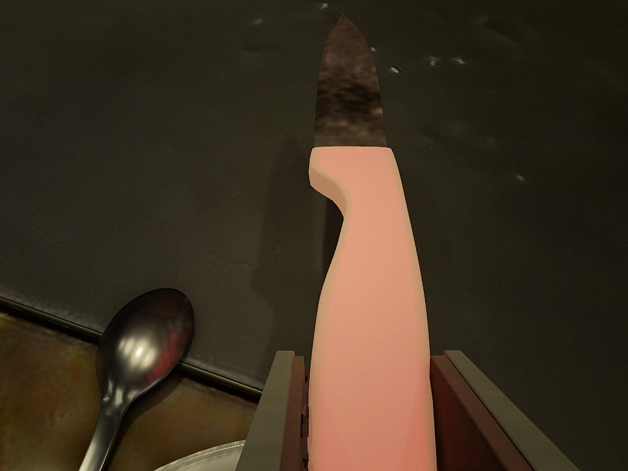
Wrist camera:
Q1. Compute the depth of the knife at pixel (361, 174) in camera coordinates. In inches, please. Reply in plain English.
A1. The range from the camera to the knife at pixel (361, 174) is 5.7 inches.

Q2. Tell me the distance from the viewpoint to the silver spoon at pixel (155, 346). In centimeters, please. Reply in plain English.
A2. From where the picture was taken, the silver spoon at pixel (155, 346) is about 17.3 centimeters away.

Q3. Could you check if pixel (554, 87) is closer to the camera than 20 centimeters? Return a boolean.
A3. false

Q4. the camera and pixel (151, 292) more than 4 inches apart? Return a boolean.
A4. true

